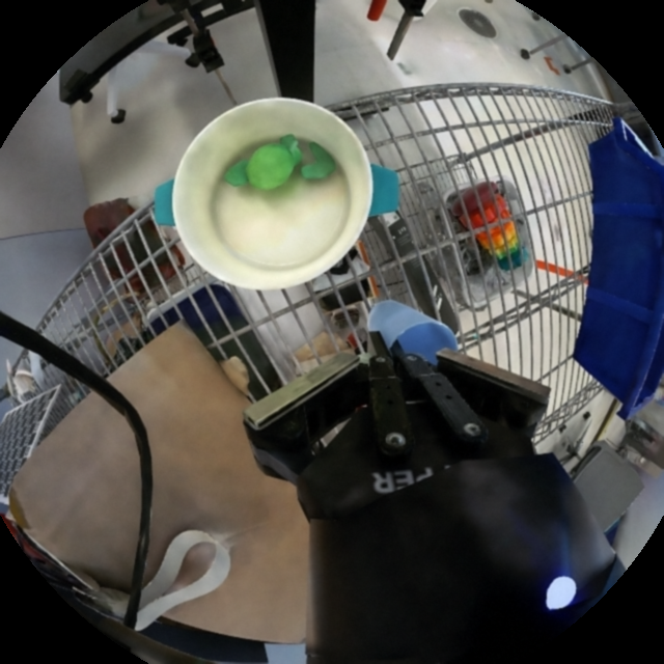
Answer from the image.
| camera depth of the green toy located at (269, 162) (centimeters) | 14 |
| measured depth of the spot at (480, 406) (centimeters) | 11 |
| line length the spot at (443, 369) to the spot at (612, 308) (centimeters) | 31 |
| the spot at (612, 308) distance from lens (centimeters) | 19 |
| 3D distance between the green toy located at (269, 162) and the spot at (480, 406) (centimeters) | 19 |
